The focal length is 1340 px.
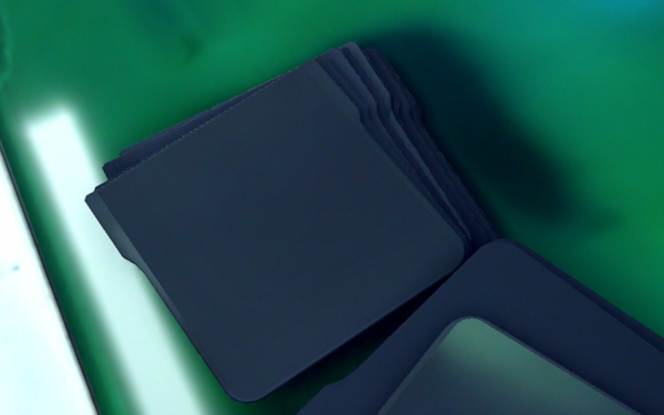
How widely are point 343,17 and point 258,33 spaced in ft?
0.157

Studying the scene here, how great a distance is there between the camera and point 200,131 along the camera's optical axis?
667 mm

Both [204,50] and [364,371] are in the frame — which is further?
[204,50]

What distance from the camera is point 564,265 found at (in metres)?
0.633

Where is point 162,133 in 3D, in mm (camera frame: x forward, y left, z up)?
(688, 87, 38)

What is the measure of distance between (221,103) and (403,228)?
0.437 ft

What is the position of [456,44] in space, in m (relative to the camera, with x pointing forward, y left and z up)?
(0.714, -0.067, 0.087)

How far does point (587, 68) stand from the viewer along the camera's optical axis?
0.692m

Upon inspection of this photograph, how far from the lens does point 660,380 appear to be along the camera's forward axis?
1.770 ft

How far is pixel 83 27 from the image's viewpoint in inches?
30.02

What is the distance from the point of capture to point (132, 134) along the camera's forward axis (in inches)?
28.16

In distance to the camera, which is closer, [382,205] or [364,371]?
[364,371]

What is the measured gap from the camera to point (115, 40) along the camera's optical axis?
0.753 meters

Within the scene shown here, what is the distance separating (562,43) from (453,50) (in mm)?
58

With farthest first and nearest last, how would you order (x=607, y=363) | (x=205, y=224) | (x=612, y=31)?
1. (x=612, y=31)
2. (x=205, y=224)
3. (x=607, y=363)

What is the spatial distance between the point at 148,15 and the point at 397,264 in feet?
0.796

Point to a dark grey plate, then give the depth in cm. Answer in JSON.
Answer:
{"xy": [254, 205], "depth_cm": 63.8}

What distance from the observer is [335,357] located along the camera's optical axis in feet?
2.052
